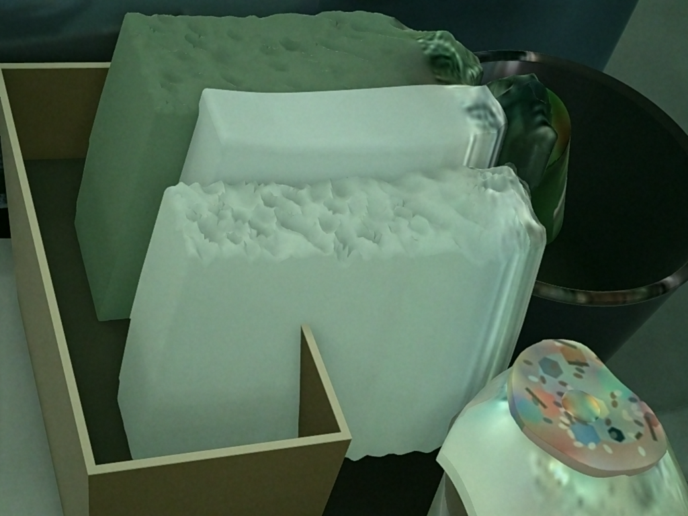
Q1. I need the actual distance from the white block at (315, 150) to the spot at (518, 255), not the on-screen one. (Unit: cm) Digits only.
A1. 15.2

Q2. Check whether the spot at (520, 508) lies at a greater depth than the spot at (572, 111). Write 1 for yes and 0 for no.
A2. 0

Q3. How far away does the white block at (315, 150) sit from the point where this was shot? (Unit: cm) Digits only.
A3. 66.7

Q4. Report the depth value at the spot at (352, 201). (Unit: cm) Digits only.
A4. 67.0

